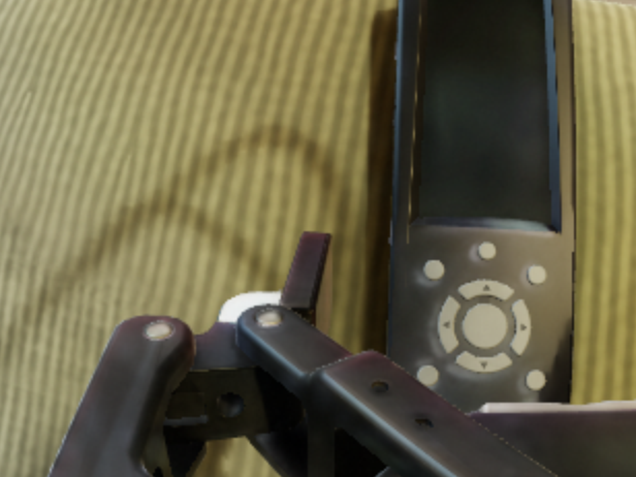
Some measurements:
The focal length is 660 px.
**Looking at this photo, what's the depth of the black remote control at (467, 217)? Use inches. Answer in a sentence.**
I'd estimate 7.7 inches.

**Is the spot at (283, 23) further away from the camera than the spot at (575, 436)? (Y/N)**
Y

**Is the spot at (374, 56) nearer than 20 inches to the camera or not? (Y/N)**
Y

